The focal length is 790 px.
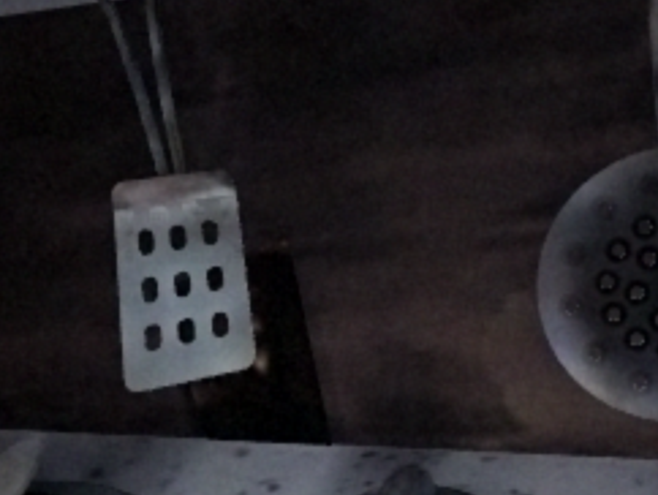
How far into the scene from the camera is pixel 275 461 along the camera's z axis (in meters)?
0.239

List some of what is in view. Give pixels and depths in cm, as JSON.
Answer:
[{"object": "turner", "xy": [161, 199], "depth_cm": 16.6}]

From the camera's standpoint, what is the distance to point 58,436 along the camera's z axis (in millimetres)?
279

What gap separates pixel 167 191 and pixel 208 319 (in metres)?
0.027

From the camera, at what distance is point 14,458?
22.6 cm

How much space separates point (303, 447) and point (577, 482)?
86mm

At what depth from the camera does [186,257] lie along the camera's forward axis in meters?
0.166

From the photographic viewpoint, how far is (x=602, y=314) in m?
0.131

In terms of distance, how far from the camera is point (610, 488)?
19.6cm

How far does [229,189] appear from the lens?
0.163m

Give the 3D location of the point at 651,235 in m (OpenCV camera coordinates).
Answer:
(0.055, -0.002, 0.129)

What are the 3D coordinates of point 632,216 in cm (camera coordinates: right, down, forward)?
(5.1, -0.5, 12.9)

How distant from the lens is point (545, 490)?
0.201 meters
